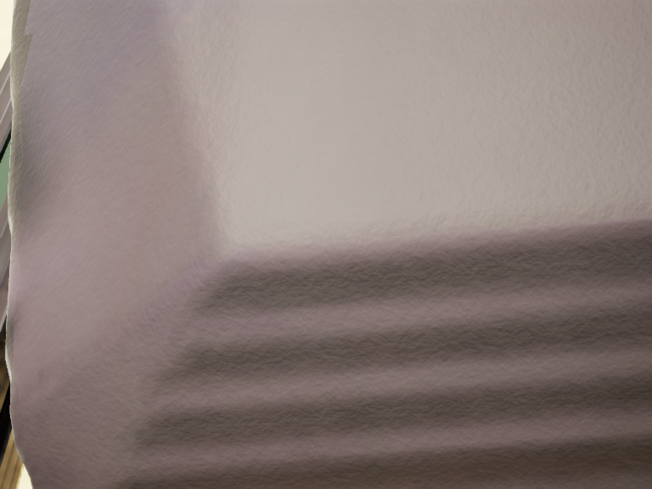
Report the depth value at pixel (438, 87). approximately 0.244m
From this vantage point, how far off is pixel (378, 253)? approximately 0.228m
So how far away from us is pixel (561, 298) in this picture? approximately 0.234m
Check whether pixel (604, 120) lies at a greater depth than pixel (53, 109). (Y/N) N
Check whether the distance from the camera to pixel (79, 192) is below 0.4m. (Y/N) Y
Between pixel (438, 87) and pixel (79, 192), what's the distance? approximately 0.095m
